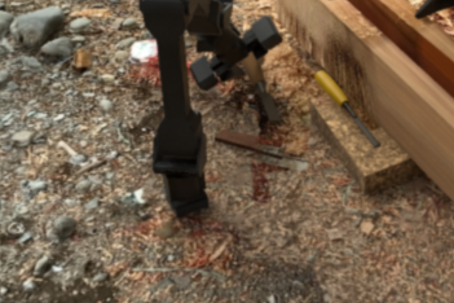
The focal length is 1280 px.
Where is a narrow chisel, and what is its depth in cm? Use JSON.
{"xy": [331, 87], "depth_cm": 241.0}
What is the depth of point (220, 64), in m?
2.478
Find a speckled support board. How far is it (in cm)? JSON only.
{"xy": [343, 130], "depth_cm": 235.0}
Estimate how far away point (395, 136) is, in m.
2.309
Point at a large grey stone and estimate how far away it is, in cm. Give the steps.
Location: (44, 23)
Endpoints: (13, 34), (63, 20)
Apparent size = sqrt((63 - 13)**2 + (34 - 20)**2) = 52 px
Real size ~ 11.0 cm
Distance from the camera = focal length * real size / apparent size = 1280 * 11.0 / 52 = 270.8 cm
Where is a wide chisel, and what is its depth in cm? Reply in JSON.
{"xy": [251, 67], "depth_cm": 252.8}
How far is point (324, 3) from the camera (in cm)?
239.5
